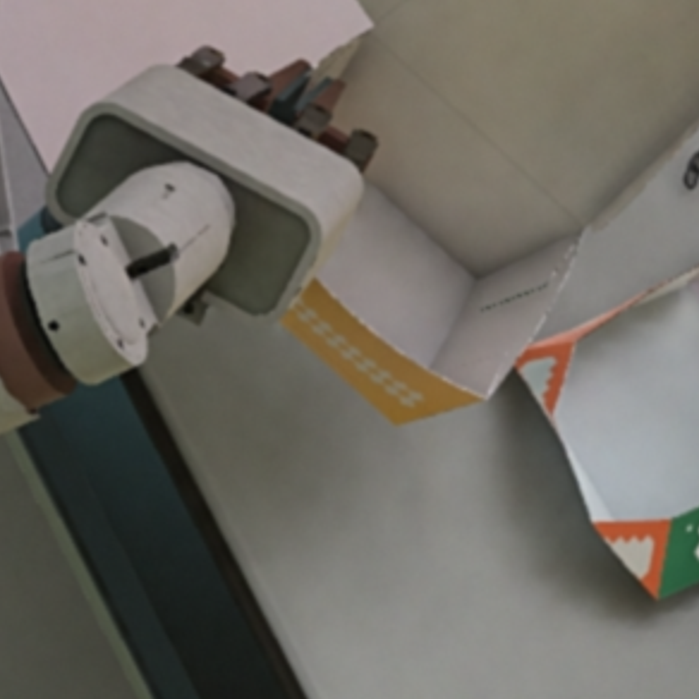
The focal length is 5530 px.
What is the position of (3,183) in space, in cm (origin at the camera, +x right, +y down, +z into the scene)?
(-10.6, -5.1, 168.5)

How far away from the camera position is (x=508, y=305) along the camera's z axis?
6.441 ft

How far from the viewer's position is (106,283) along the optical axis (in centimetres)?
161.4

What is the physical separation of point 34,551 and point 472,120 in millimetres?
230

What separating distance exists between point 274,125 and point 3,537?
0.283 metres

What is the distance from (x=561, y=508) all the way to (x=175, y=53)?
1.187 metres

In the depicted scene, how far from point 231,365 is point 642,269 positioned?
0.697 ft

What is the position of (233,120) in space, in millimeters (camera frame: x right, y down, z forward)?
(-38, -74, 1790)

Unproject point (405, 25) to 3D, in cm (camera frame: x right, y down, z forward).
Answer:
(2.0, -11.4, 194.3)

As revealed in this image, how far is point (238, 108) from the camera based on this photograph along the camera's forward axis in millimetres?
1807

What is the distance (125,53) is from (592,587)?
118.5cm

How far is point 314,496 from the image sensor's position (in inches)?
78.04

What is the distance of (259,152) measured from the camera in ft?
5.810

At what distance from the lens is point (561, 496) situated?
80.77 inches

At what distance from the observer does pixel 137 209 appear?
1.661 m

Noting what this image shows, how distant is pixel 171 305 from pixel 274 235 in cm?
9.8

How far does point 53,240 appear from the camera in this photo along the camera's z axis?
1.615 m

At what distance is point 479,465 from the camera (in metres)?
2.035
